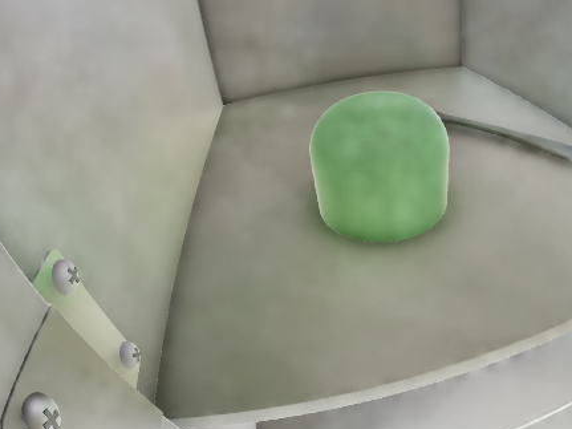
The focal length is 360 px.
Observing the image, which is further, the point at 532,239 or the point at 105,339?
the point at 532,239

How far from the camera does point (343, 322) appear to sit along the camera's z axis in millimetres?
107

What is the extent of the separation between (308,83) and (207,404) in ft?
0.946

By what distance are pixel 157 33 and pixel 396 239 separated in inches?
6.08

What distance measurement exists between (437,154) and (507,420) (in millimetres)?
156

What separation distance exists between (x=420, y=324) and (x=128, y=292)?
89mm

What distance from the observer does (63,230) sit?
3.04 inches

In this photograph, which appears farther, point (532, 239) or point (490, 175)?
point (490, 175)

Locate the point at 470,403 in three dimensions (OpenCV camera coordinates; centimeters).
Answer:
(10.2, 10.8, 16.5)

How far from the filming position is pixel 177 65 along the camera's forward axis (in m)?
0.194

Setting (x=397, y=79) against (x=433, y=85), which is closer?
(x=433, y=85)

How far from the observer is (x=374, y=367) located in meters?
0.091

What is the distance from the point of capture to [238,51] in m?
0.296

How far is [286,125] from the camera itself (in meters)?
0.247

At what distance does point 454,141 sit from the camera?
184 mm

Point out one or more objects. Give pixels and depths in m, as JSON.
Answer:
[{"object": "utensil", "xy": [559, 149], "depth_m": 0.151}]

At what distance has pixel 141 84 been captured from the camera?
0.140 metres

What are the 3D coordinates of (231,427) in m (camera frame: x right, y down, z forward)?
(-0.029, 0.101, 0.152)
